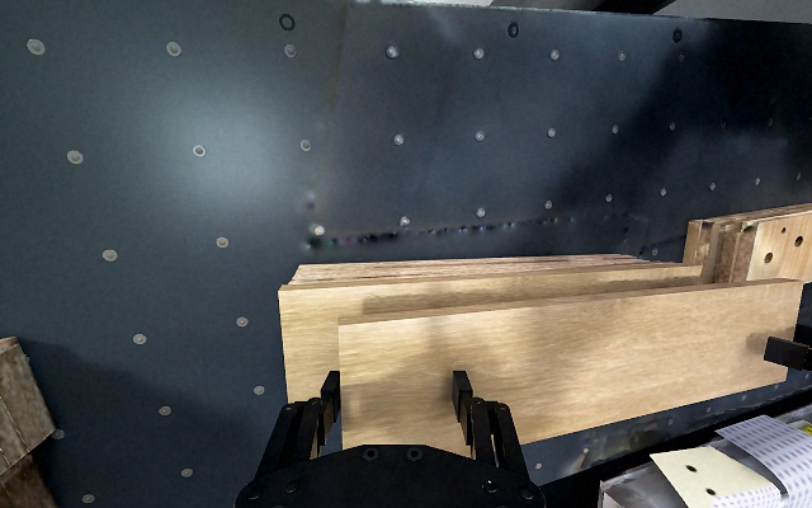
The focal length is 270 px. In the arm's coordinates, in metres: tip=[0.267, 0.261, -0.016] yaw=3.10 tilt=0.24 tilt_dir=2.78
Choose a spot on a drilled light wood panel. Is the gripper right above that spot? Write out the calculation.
Drilled light wood panel: pixel (704, 249)
Where the gripper would land: (395, 377)
Gap right in the image ~ 0.427 m
Gap up in the image ~ 0.033 m
Image right, in the arm's axes = (cos(yaw), sin(yaw)) = (cos(3.10), sin(3.10)) = (-0.999, 0.042)
Image up, in the arm's axes = (-sin(yaw), cos(yaw)) = (-0.042, -0.999)
Move = gap right * image right + gap up * image up = 0.427 * (-0.999, 0.042) + 0.033 * (-0.042, -0.999) = (-0.428, -0.015) m
New position = tip + move = (0.267, 0.261) + (-0.428, -0.015) = (-0.161, 0.246) m
Length of the move = sqrt((-0.428)**2 + (-0.015)**2) = 0.428 m
Lined up (within 0.02 m)? 0.428 >= 0.02, so no
